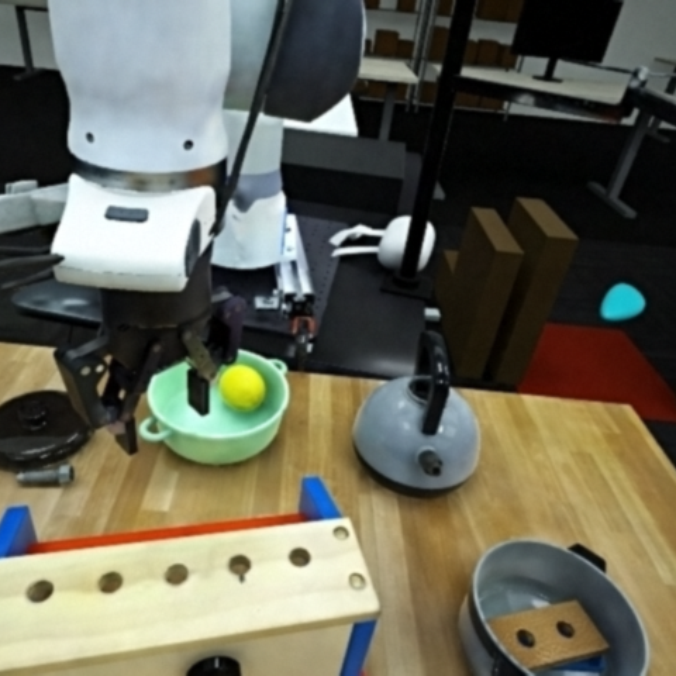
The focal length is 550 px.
Tell me the distance from the viewpoint to the black pot lid at [11, 428]. Use inches. Just the number.
Answer: 22.9
Let's figure out how wide the yellow toy lemon at [251, 387] is. Use inches. Just the number.
Answer: 2.0
Estimate depth: the grey kettle at [442, 445]. Use inches. Just the number.
Answer: 21.3
Between the yellow toy lemon at [251, 387] and the wooden plate at [593, 645], what's closest to the camera?
Answer: wooden plate
Estimate how far the black pot lid at [11, 428] lies from the grey kettle at [442, 445] in the physical scene. Use inches. Just the number.
Answer: 17.7
